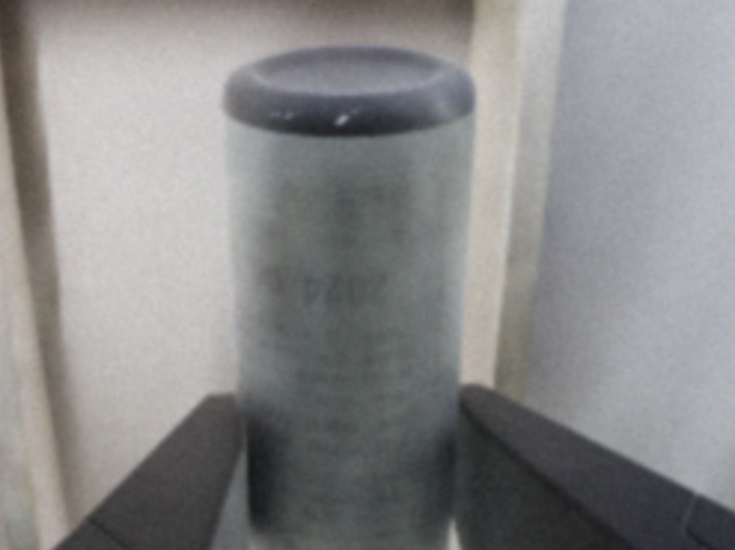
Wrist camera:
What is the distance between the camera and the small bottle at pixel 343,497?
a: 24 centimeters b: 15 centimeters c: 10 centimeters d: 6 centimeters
c
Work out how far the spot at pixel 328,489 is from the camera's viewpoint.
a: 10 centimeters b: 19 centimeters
a
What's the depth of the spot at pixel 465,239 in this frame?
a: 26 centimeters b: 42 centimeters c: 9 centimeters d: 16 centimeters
c
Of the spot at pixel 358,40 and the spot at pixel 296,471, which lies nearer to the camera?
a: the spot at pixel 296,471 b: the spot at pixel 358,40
a
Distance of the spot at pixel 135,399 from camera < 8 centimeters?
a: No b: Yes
a
